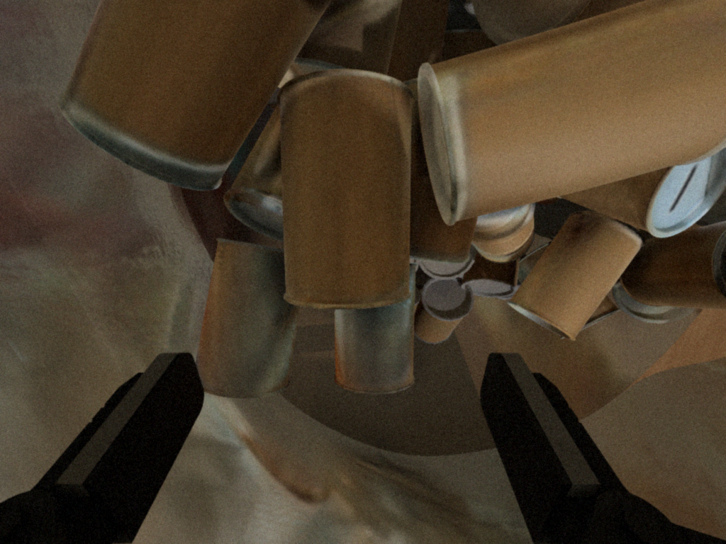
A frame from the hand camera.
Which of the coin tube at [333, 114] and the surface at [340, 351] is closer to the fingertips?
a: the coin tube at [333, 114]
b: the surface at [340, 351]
a: the coin tube at [333, 114]
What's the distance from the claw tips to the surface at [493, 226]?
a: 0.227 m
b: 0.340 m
a: 0.227 m
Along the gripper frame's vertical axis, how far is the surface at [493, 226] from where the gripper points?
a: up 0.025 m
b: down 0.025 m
b: down 0.025 m
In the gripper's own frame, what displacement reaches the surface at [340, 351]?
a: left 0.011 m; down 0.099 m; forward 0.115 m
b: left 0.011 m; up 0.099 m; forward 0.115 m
a: left 0.011 m; down 0.099 m; forward 0.115 m
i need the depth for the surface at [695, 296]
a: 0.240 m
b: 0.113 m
a: 0.240 m
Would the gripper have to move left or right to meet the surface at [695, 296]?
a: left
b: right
b: right
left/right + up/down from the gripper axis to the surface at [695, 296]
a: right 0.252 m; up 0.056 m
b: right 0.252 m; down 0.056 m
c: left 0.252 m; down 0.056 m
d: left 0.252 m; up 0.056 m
b: right 0.252 m; down 0.056 m
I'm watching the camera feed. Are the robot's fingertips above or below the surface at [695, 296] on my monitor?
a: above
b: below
b: below
